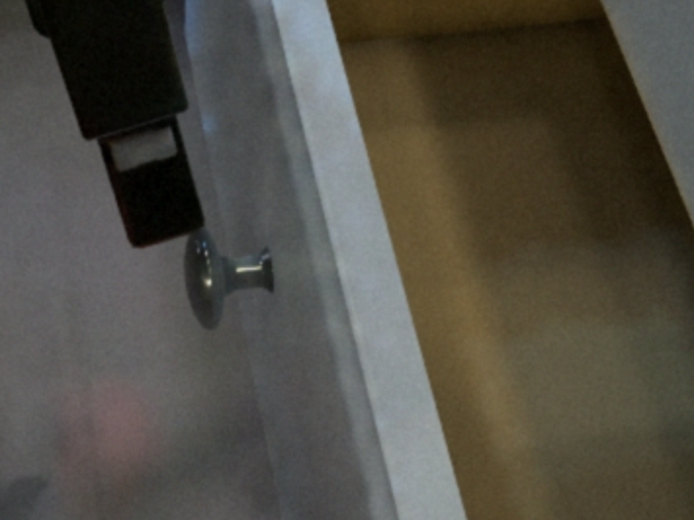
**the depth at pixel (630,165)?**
About 51cm.

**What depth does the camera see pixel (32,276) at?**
About 130cm.

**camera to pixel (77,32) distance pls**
About 31cm.

